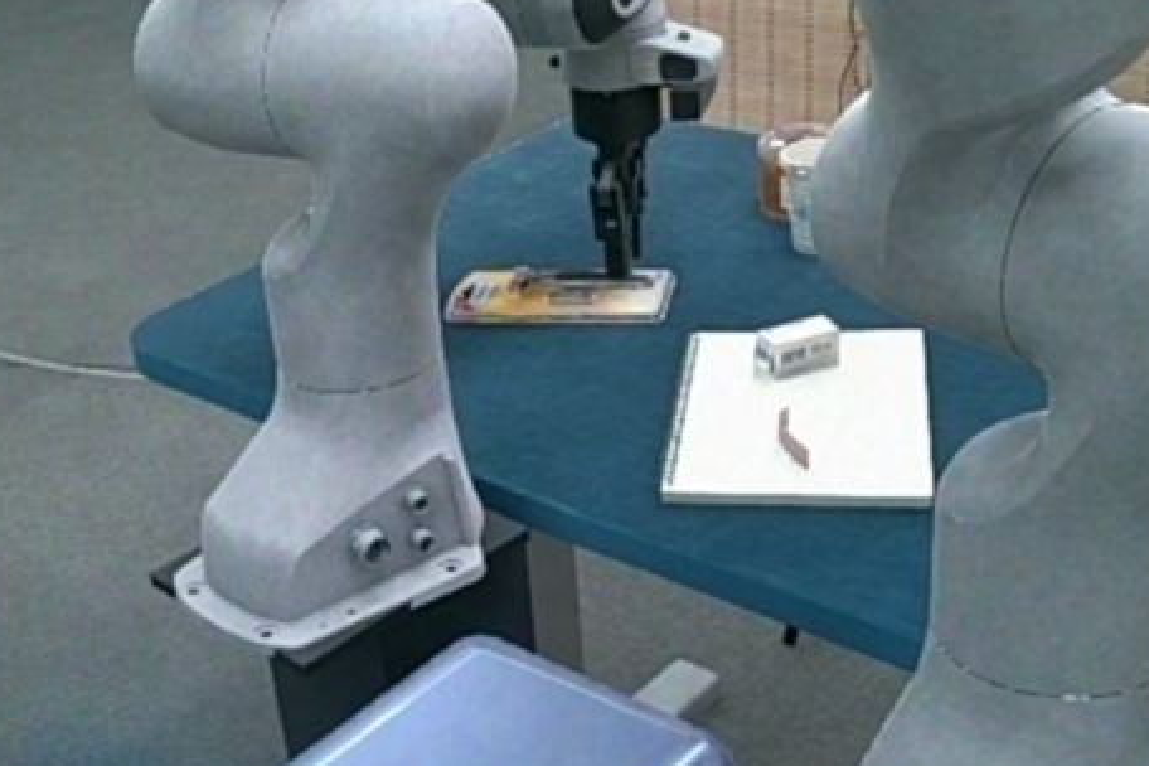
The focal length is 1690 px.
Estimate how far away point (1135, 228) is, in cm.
62.0
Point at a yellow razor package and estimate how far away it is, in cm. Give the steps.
Pixel: (527, 291)
Endpoints: (453, 293), (669, 297)
Size in the image = √((669 - 453)² + (297 - 293)²) = 216 px
True size ≈ 19.5 cm
Distance = focal length · true size / size in the image = 1690 · 19.5 / 216 = 152.6 cm
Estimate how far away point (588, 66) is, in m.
1.363
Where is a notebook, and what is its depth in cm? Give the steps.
Pixel: (857, 439)
Endpoints: (670, 418), (927, 418)
Size in the image = 927 - 670 = 257 px
True size ≈ 18.5 cm
Distance = focal length · true size / size in the image = 1690 · 18.5 / 257 = 121.7 cm
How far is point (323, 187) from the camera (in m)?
1.004
